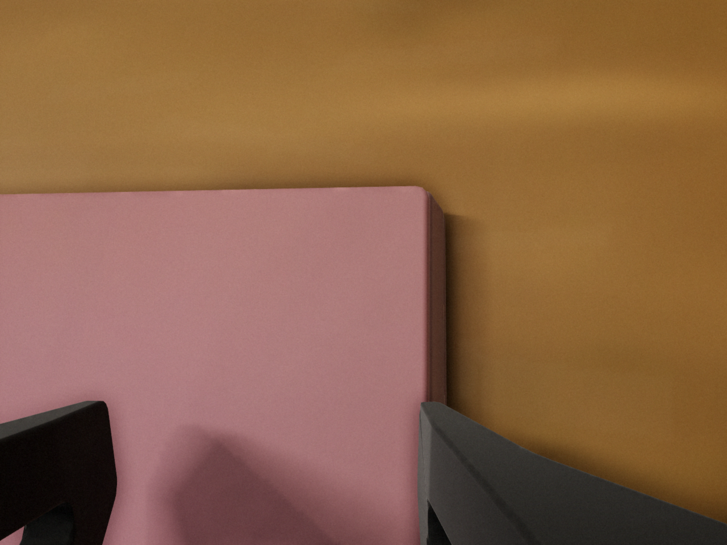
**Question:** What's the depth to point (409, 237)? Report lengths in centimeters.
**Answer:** Roughly 11.9 cm from the viewpoint.

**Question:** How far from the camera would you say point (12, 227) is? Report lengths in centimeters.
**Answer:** Close to 12.9 cm.

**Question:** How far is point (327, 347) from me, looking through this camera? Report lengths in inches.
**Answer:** I'd estimate 4.5 in.

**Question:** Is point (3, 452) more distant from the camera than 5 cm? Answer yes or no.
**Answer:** yes

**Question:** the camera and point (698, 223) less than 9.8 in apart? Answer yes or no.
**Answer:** yes

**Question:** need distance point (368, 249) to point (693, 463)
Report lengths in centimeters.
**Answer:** That's roughly 6.0 cm.

